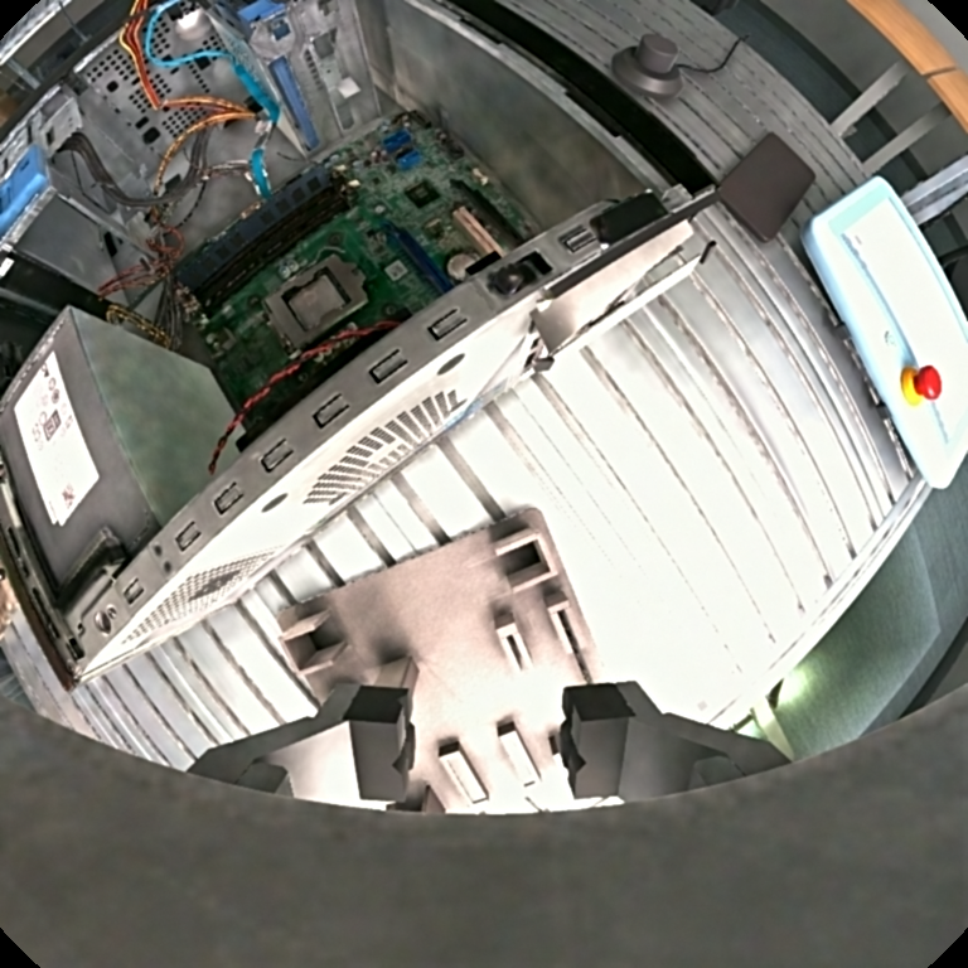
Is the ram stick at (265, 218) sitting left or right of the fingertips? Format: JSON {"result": "left"}
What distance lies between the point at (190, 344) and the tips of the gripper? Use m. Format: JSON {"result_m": 0.346}
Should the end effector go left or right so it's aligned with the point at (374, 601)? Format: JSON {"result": "left"}
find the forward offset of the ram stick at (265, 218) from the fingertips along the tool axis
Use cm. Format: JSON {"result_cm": 18.3}
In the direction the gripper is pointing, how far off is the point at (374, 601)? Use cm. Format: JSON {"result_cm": 21.6}
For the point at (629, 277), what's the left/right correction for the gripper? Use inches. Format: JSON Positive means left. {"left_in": -2.2}
